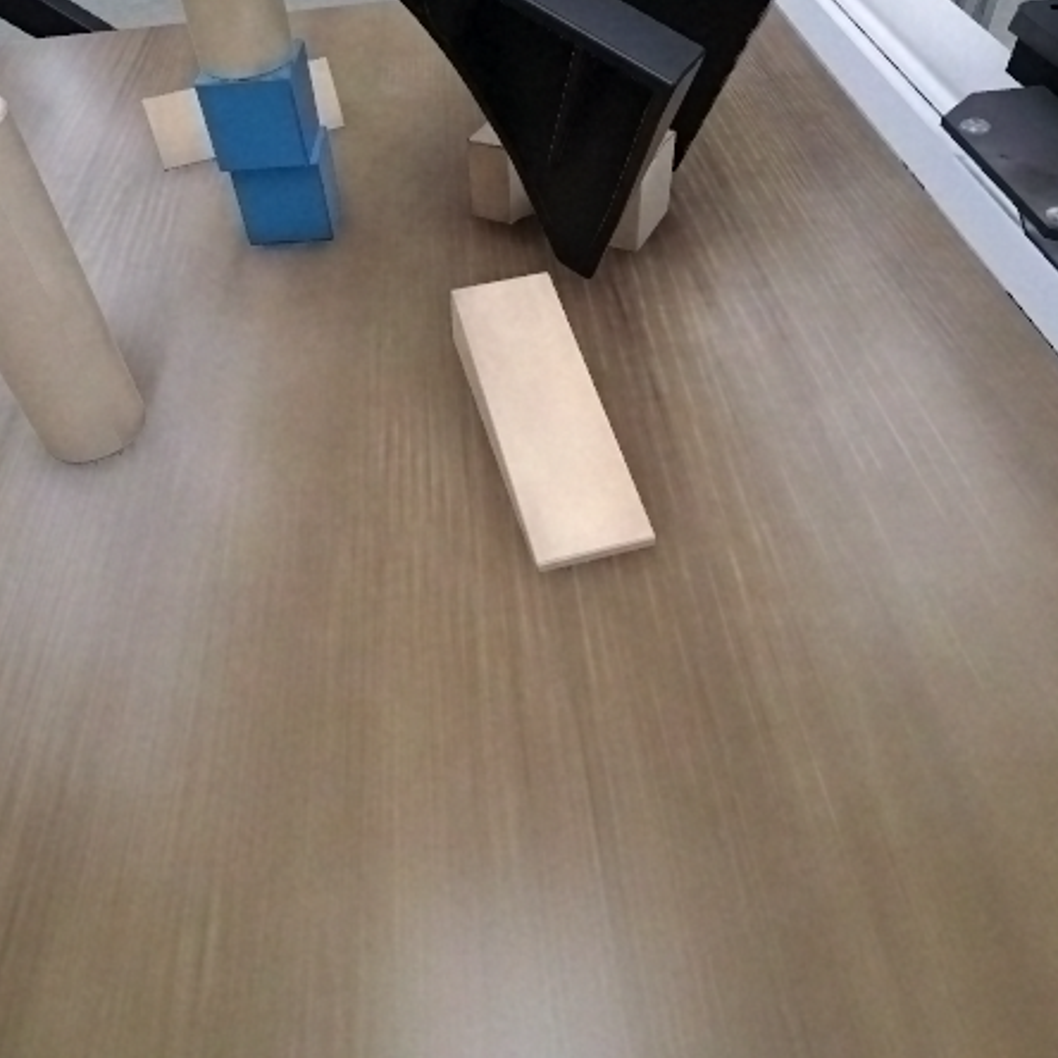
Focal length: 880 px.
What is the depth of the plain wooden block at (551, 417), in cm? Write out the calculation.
Real size ≈ 3.0 cm
Endpoints: (488, 440), (600, 400)
Size in pixels = sqrt((600 - 488)^2 + (440 - 400)^2) = 119 px
Depth = focal length * real size / size in pixels = 880 * 3.0 / 119 = 22.2 cm
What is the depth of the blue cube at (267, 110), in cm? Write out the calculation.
Real size ≈ 3.7 cm
Endpoints: (207, 128), (314, 98)
Size in pixels = sqrt((314 - 207)^2 + (128 - 98)^2) = 111 px
Depth = focal length * real size / size in pixels = 880 * 3.7 / 111 = 29.3 cm
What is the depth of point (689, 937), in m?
0.151
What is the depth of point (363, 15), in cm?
45.3
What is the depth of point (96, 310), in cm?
22.4
